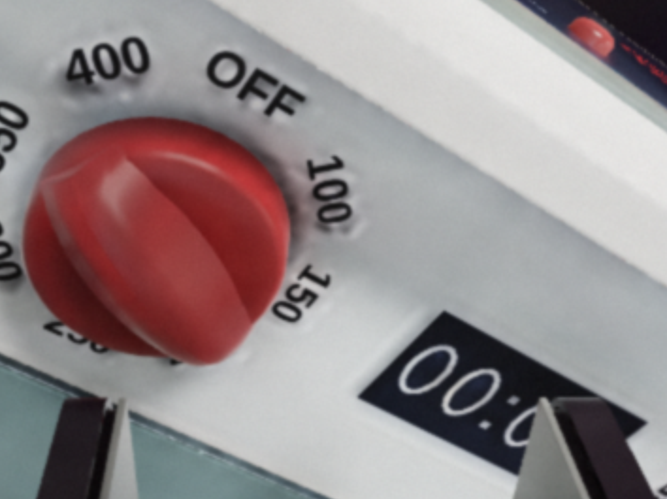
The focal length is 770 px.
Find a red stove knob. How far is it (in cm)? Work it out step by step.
Location: (162, 283)
Edge pixels: (26, 204), (286, 269)
Span in the image = sqrt((286 - 26)**2 + (269 - 204)**2) = 268 px
Actual span ~ 3.7 cm
Depth = focal length * actual span / span in the image = 770 * 3.7 / 268 = 10.6 cm
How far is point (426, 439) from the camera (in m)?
0.14
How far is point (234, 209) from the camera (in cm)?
10.4
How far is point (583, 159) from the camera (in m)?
0.09
